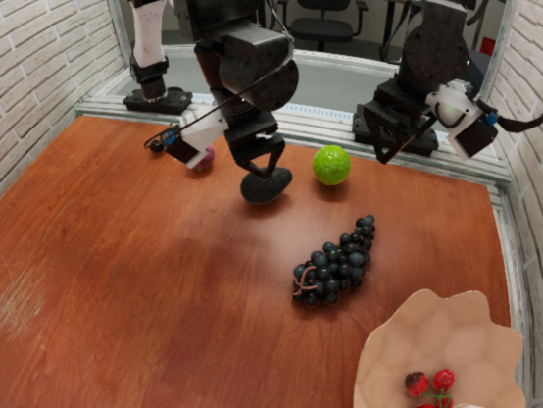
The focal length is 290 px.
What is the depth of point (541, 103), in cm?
37.3
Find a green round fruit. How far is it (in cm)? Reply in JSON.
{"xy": [331, 172], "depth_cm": 47.9}
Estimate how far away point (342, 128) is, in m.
0.638
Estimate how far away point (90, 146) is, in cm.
67.0
